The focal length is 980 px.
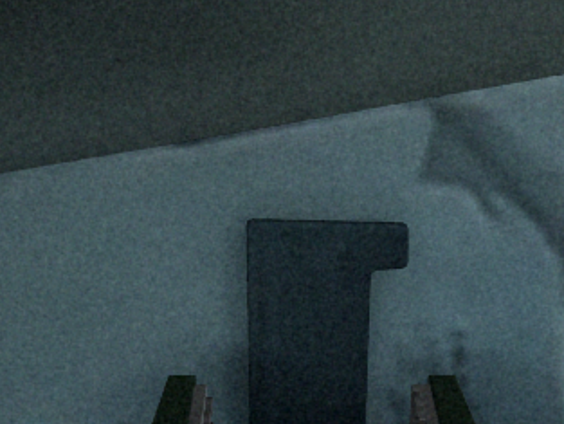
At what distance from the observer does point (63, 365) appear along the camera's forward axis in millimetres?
187

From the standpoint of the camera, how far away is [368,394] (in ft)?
0.619

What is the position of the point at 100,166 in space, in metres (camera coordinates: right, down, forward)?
(-0.032, -0.008, 0.172)

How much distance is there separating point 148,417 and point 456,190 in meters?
0.075

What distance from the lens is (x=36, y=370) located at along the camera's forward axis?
0.188 metres

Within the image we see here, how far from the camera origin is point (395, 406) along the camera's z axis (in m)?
0.190

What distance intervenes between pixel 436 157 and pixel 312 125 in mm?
22

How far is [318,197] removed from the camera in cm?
17.3

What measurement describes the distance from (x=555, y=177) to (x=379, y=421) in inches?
2.31

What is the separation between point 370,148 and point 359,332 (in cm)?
3.5

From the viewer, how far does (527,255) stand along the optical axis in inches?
6.97

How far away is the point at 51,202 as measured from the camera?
0.175 metres

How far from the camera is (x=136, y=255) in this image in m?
0.178

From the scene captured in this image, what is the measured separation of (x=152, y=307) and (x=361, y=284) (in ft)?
0.129

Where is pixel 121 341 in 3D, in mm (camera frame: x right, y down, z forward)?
(-31, 25, 185)

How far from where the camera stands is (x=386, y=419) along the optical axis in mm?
191

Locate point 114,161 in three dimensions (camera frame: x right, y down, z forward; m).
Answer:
(-0.029, -0.009, 0.171)

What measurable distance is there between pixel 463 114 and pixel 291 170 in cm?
3.1
